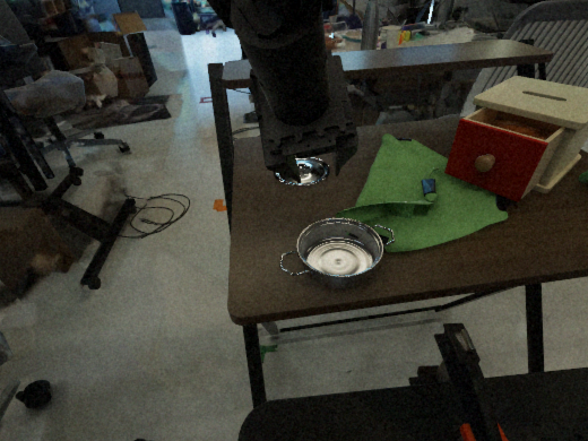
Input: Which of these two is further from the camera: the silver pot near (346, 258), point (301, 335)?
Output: Point (301, 335)
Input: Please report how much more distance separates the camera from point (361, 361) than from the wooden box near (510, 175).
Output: 22.4 in
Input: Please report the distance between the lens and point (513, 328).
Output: 42.0 in
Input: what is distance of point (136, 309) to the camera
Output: 47.9 in
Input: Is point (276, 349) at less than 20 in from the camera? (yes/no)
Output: No
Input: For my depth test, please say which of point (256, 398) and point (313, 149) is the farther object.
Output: Point (256, 398)
